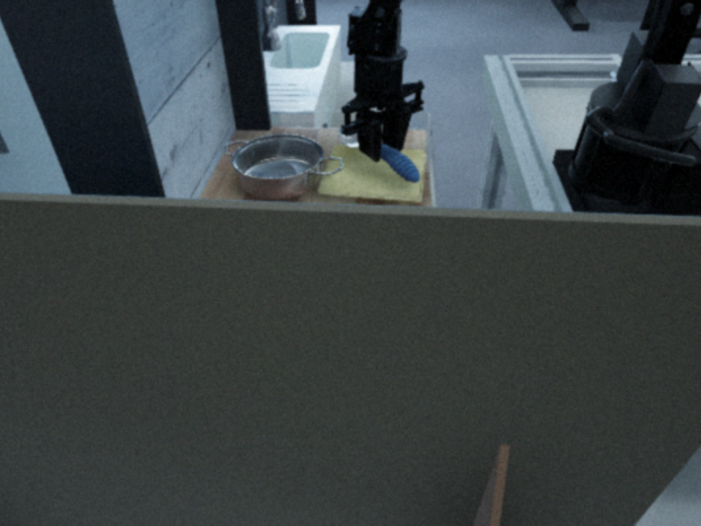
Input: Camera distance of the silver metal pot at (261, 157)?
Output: 61.6cm
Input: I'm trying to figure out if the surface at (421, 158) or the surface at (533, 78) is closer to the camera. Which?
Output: the surface at (421, 158)
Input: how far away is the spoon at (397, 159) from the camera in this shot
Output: 55.0cm
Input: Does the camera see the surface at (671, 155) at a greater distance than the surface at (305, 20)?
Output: no
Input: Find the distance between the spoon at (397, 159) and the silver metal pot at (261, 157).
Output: 16.6cm
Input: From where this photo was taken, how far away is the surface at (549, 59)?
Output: 89.1cm
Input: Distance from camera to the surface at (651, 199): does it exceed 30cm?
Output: yes
